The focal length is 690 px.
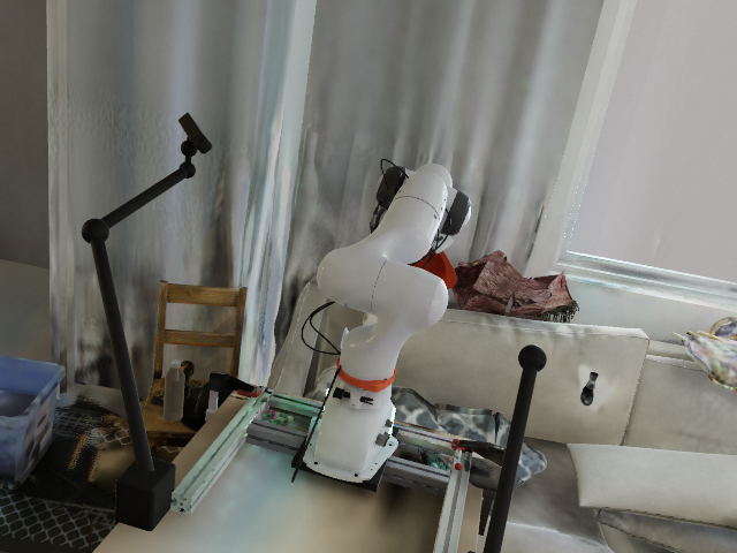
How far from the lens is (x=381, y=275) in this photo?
4.143 ft

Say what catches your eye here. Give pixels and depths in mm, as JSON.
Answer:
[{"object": "wooden chair", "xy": [218, 297], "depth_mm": 2349}, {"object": "maroon fabric", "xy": [533, 296], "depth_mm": 2156}, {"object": "bottle", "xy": [176, 400], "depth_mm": 2148}]

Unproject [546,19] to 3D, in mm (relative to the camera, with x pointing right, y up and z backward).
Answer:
(533, 771, -2066)

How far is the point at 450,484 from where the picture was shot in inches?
52.11

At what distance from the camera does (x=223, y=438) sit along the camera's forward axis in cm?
135.0

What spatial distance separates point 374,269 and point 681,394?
1459 mm

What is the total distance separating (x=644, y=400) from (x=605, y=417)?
0.519ft

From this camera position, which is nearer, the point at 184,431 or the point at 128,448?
the point at 184,431

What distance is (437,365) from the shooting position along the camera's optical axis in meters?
2.19

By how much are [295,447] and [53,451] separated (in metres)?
1.44

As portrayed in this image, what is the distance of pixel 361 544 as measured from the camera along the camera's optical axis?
3.922ft

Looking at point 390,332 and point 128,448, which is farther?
point 128,448

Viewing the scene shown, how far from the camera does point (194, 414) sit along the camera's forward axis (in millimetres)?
2224

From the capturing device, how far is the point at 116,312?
1.27 meters

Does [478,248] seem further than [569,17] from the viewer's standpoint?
Yes

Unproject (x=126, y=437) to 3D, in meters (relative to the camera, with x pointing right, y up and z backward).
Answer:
(-0.903, -0.599, -2.570)

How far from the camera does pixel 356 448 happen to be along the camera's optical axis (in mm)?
1295

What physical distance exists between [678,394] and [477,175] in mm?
972
